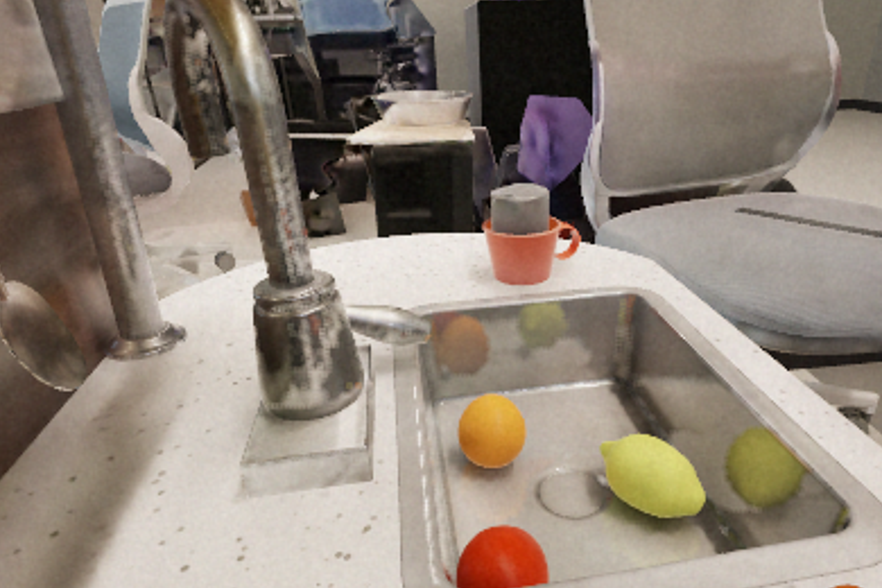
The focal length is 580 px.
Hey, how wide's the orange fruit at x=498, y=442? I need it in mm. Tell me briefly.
Something like 41 mm.

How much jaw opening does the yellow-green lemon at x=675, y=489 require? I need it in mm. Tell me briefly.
About 38 mm.

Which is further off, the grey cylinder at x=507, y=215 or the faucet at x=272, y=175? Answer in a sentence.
It's the grey cylinder.

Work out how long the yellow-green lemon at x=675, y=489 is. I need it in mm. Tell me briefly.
Around 60 mm long.

